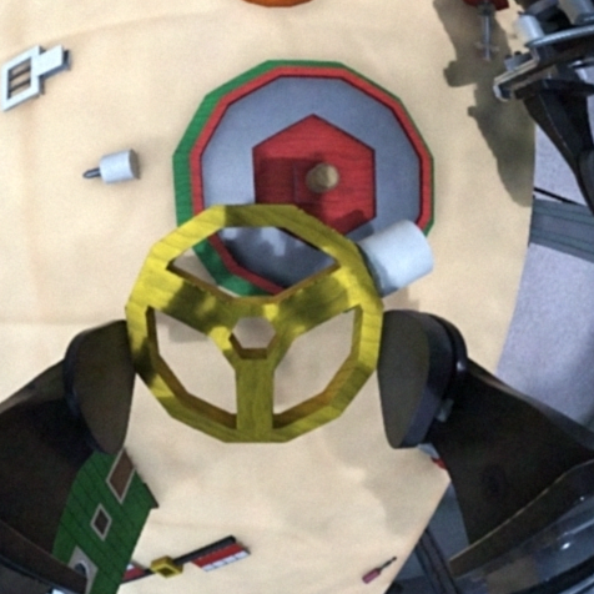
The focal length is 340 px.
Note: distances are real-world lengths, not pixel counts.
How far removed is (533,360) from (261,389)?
4.697ft

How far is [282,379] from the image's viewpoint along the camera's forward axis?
249 millimetres

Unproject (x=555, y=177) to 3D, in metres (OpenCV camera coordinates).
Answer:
(0.953, -0.467, 0.969)

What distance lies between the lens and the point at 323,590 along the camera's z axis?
0.341 meters

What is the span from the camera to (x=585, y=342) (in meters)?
1.170

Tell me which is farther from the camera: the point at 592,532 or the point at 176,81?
the point at 176,81

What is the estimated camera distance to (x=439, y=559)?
2.009 ft

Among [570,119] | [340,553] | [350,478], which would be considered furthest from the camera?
[340,553]

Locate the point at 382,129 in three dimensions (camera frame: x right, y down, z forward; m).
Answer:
(0.053, -0.102, 0.188)

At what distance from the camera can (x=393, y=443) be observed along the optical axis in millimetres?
94

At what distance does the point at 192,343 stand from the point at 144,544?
0.267m

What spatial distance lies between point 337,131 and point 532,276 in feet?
3.918

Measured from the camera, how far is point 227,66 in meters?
0.190

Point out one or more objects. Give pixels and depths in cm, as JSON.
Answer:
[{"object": "outer sails", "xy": [212, 553], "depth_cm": 28.7}, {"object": "yellow spoked ring", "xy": [201, 310], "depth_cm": 10.3}, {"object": "small grey cylinder", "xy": [116, 169], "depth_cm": 18.1}]

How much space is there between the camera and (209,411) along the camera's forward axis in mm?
118

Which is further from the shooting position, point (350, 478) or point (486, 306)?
point (350, 478)

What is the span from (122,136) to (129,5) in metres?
0.110

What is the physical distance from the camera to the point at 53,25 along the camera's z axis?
157 millimetres
